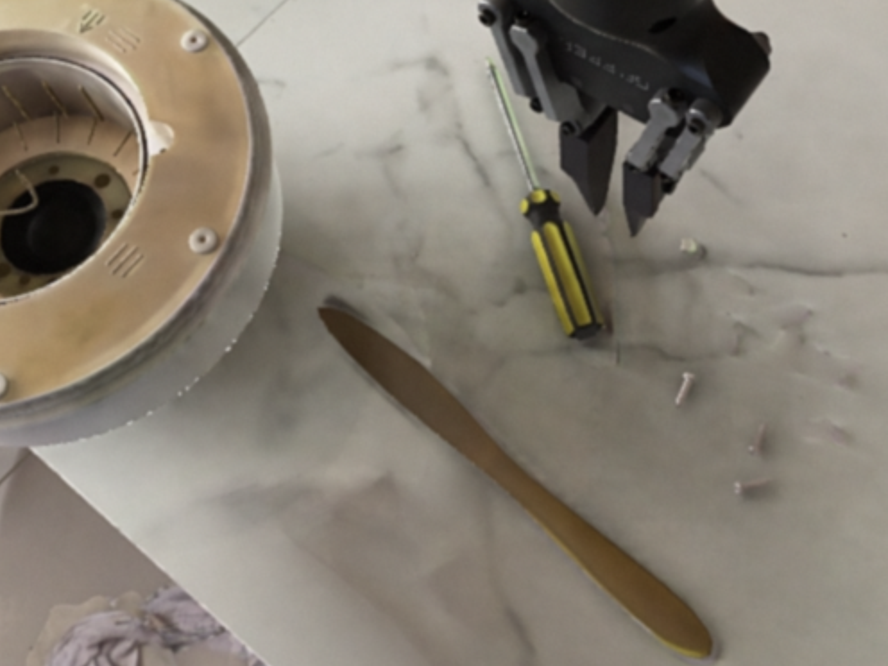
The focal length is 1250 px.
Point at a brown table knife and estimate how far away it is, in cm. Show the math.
Location: (645, 588)
Edges: (329, 308), (708, 655)
Apparent size = sqrt((708 - 329)^2 + (655 - 308)^2) = 514 px
True size: about 21.6 cm
Distance from the camera = focal length * true size / apparent size = 1250 * 21.6 / 514 = 52.5 cm
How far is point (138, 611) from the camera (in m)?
1.397
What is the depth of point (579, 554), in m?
0.493
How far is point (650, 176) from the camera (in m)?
0.436
